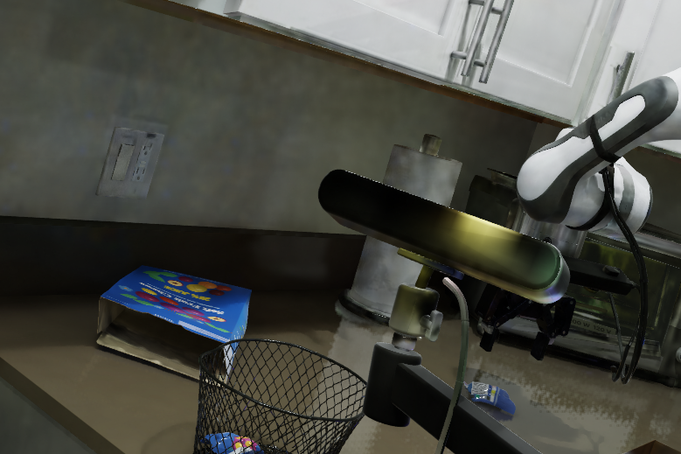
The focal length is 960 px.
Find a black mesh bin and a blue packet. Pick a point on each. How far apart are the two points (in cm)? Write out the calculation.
Black mesh bin: at (356, 419), depth ≈ 92.0 cm
Blue packet: at (483, 392), depth ≈ 143.4 cm
Offset in the image plane ≈ 27.7 cm
Depth offset = 143.4 - 92.0 = 51.4 cm
Total distance = √(offset in the image plane² + depth offset²) = √(27.7² + 51.4²) = 58.4 cm
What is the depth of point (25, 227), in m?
1.274
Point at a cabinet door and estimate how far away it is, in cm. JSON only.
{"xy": [415, 22], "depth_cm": 125.2}
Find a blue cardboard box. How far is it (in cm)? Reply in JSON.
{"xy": [175, 322], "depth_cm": 118.4}
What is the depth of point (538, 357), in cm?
142.3
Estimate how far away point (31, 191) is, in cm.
128.2
